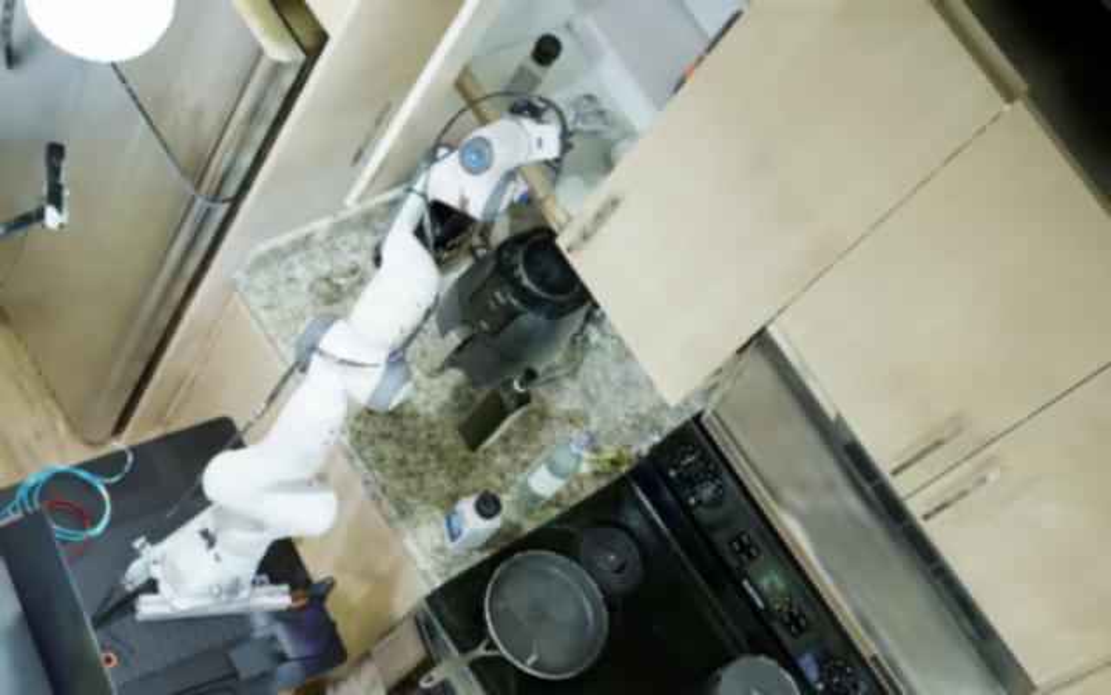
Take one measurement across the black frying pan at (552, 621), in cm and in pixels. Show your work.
Actual span ≈ 22.5 cm
Edge pixels: (508, 559), (514, 665)
Span in pixels = √((514 - 508)² + (665 - 559)²) = 106 px
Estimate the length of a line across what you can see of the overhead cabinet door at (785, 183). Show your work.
Actual span ≈ 41.0 cm
Edge pixels: (688, 78), (847, 251)
Span in pixels = √((847 - 688)² + (251 - 78)²) = 235 px
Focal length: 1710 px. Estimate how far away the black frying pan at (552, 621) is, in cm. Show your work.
Depth = focal length × actual span / span in pixels = 1710 × 22.5 / 106 = 363.0 cm
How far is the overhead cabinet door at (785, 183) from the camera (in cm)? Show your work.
Depth = focal length × actual span / span in pixels = 1710 × 41.0 / 235 = 298.3 cm
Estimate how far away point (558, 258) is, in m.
3.669
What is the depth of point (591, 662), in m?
3.518
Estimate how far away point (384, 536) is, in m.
3.734
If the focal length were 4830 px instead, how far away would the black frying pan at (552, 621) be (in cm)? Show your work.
Depth = focal length × actual span / span in pixels = 4830 × 22.5 / 106 = 1025.2 cm
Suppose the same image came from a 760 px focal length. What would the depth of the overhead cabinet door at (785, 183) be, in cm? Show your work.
Depth = focal length × actual span / span in pixels = 760 × 41.0 / 235 = 132.6 cm
